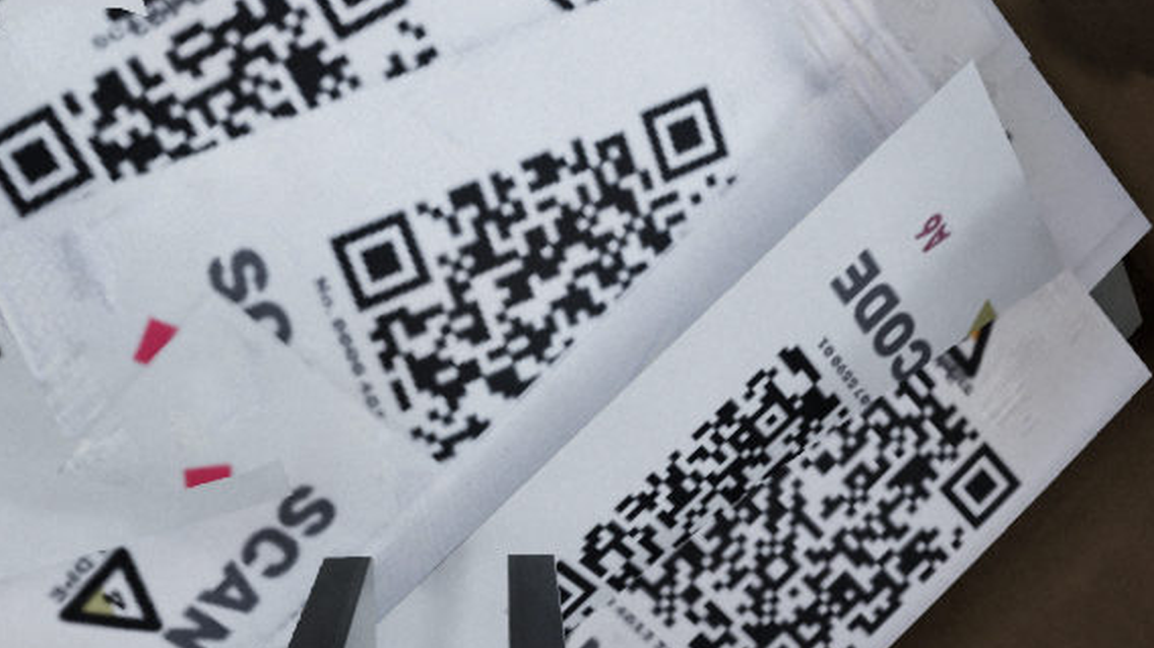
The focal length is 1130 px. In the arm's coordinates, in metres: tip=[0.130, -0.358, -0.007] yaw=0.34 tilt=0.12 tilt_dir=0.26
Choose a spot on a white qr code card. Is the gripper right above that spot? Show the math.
White qr code card: at (868, 275)
Going straight down, the gripper lands at: (432, 539)
Error right in the picture ~ 0.074 m
Error up in the picture ~ 0.043 m
Picture right, in the arm's axes = (cos(yaw), sin(yaw)) = (cos(0.34), sin(0.34)) = (0.943, 0.333)
Picture up, in the arm's axes = (-sin(yaw), cos(yaw)) = (-0.333, 0.943)
Move = error right * picture right + error up * picture up = 0.074 * (0.943, 0.333) + 0.043 * (-0.333, 0.943) = (0.055, 0.065) m
Target = tip + move = (0.130, -0.358) + (0.055, 0.065) = (0.185, -0.293) m
Length of the move = sqrt(0.055**2 + 0.065**2) = 0.085 m
Lined up (within 0.02 m)? 0.085 >= 0.02, so no
